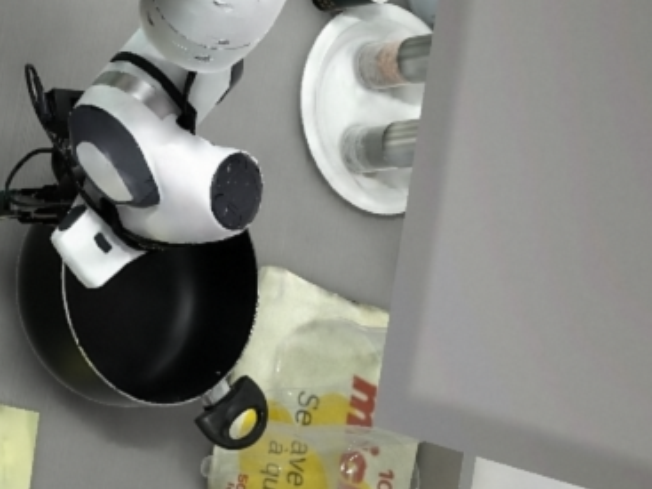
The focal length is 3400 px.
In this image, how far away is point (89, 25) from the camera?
3412 millimetres

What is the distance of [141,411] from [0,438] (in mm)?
175

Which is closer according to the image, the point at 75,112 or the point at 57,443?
the point at 75,112

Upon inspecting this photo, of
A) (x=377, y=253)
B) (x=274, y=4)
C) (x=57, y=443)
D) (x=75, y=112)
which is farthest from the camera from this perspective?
(x=377, y=253)

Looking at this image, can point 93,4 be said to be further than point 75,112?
Yes

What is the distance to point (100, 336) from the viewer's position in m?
3.39

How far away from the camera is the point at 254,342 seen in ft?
11.53

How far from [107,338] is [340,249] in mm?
325

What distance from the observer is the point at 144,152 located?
2.93m

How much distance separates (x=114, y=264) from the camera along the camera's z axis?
9.998ft

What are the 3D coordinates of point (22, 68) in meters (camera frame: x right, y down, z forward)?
(-0.301, -0.174, 3.356)

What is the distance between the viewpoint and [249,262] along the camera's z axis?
340.4 centimetres

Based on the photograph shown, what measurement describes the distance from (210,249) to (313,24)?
0.30 m

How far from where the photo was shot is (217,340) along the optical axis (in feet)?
11.22

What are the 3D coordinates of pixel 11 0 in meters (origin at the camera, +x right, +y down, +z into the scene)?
(-0.311, -0.241, 3.352)

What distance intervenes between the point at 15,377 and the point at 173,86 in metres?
0.50

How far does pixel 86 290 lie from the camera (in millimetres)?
3384
